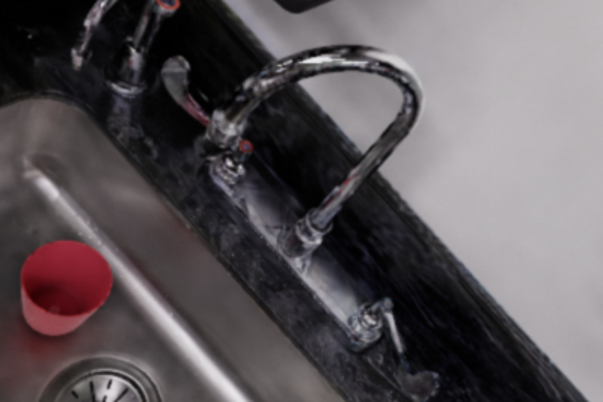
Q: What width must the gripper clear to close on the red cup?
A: 9.1 cm
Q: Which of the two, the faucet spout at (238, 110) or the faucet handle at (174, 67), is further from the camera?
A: the faucet handle
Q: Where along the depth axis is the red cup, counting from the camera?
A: 67.7 cm
